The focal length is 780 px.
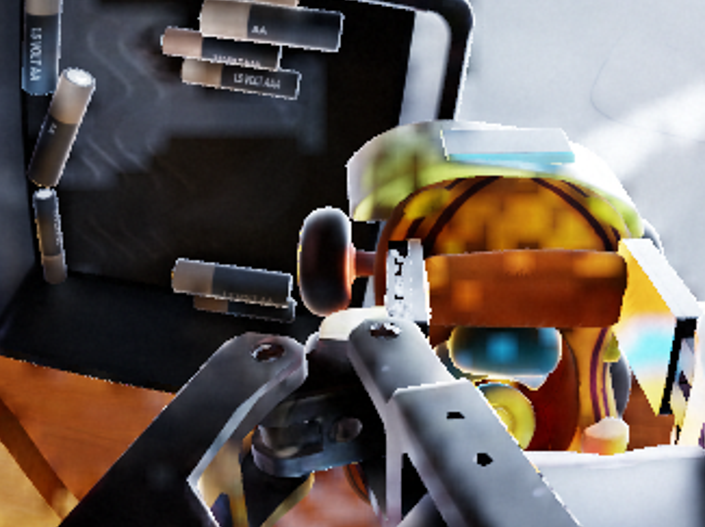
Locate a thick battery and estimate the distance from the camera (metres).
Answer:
[66,92], 0.270 metres

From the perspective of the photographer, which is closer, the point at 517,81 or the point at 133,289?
the point at 517,81

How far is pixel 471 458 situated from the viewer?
0.290ft

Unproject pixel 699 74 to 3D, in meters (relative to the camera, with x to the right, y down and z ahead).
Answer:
(0.129, -0.070, 0.265)

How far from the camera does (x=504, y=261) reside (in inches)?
6.17

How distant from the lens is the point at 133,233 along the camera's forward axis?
1.043 ft

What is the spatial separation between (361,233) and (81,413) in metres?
0.189

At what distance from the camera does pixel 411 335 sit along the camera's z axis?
123 millimetres

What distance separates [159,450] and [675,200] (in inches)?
10.27

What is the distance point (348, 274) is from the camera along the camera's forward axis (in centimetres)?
20.5

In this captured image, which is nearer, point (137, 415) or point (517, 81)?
point (517, 81)

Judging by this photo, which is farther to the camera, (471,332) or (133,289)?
(133,289)

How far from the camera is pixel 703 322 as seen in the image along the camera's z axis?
0.122m

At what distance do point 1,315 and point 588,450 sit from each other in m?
0.234

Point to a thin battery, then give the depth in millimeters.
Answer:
[241,81], 268 millimeters

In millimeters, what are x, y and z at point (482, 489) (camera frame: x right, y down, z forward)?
(14, 25, 84)

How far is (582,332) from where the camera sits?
179 millimetres

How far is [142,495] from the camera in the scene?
8.9cm

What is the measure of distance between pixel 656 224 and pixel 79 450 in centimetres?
31.7
